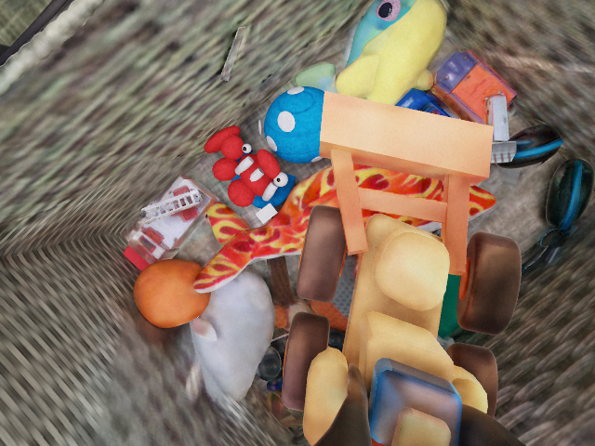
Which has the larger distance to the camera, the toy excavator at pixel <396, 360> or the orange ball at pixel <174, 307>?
the orange ball
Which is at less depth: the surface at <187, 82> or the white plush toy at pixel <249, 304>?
the surface at <187, 82>
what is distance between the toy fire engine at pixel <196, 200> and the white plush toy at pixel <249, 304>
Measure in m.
0.126 meters
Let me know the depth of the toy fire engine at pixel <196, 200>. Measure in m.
0.536 meters
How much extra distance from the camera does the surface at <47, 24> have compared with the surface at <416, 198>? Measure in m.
0.064 meters
